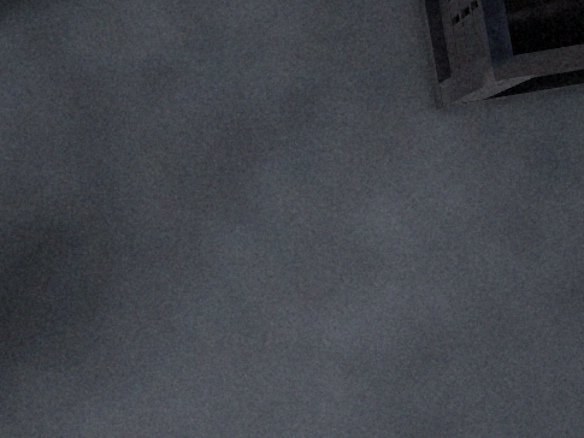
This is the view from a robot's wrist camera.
- Measure the straight-line distance from the surface at 370,235 to the surface at 75,75. Round it.
- 11 inches.
- Any idea how far the surface at 277,138 is from the surface at 548,191? Round it.
- 9 inches.
- From the camera's point of view, is the surface at 548,191 more than 30 inches away? Yes or no?
- Yes.
- What distance is the surface at 370,235 from the camera at? Round it.
- 44 inches.
- Tell me how far into the scene the surface at 75,75 sits, measured from the camera. Round it.
- 43 inches.
